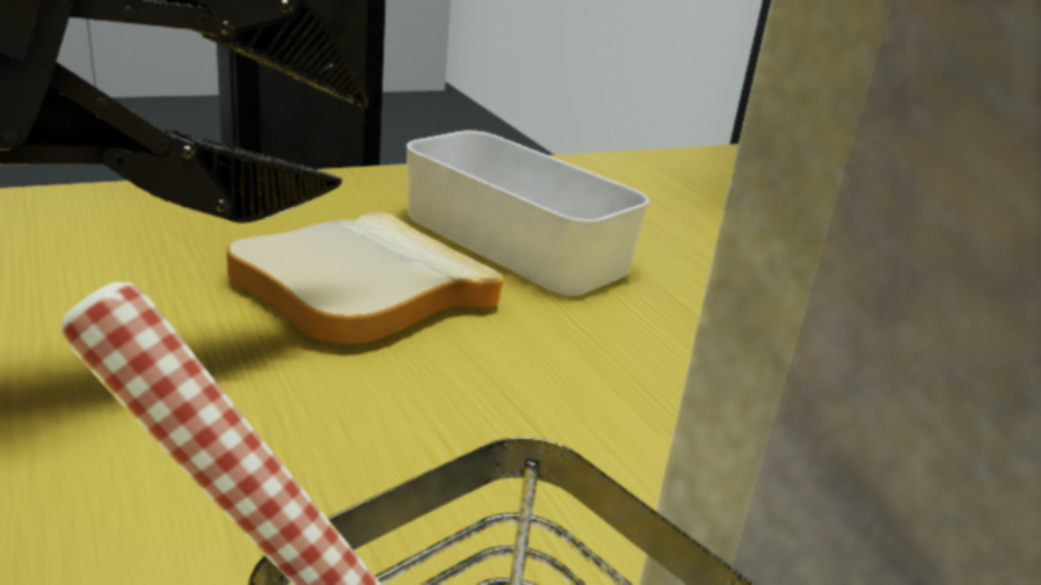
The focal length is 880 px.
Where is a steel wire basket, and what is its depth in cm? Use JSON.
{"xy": [403, 505], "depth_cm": 17.4}
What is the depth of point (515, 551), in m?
0.201
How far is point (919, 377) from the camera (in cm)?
14.4
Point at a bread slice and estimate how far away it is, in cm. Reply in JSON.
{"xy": [370, 297], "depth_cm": 41.7}
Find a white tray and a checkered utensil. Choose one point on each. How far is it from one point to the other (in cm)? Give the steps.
White tray: pixel (495, 213), depth ≈ 49.5 cm
Checkered utensil: pixel (198, 435), depth ≈ 13.8 cm
Difference across the image ≈ 7.6 cm
Depth difference = 49.5 - 13.8 = 35.7 cm
Straight-line distance = sqrt(difference across the image^2 + depth difference^2) = sqrt(7.6^2 + 35.7^2) = 36.5 cm
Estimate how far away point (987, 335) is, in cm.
13.2
